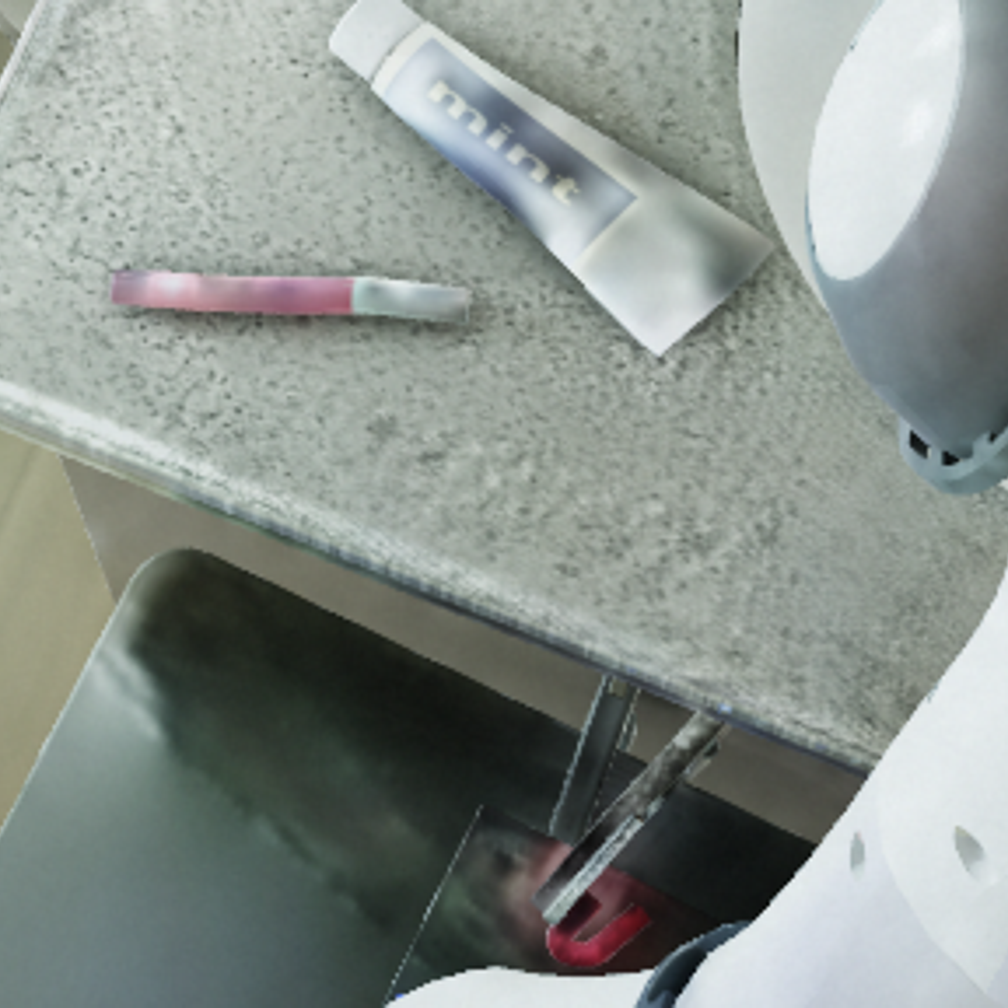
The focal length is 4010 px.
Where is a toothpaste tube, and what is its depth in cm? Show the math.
Location: (568, 176)
Endpoints: (420, 25), (719, 303)
Size in pixels = sqrt((719 - 420)**2 + (303 - 25)**2) = 408 px
True size ~ 13.9 cm
Depth = focal length * true size / size in pixels = 4010 * 13.9 / 408 = 136.6 cm
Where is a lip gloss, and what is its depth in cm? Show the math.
Location: (127, 292)
Endpoints: (112, 284), (468, 303)
Size in pixels = sqrt((468 - 112)**2 + (303 - 284)**2) = 357 px
True size ~ 12.1 cm
Depth = focal length * true size / size in pixels = 4010 * 12.1 / 357 = 135.9 cm
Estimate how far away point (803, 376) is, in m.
1.358
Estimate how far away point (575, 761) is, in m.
1.430
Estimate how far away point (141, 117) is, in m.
1.397
